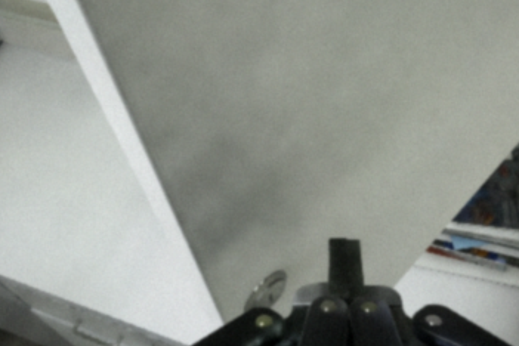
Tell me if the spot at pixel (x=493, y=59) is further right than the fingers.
yes

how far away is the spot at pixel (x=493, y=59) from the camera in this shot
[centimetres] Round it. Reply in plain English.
I'd say 30 centimetres.

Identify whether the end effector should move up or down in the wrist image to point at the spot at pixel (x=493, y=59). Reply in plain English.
Move up in the image.

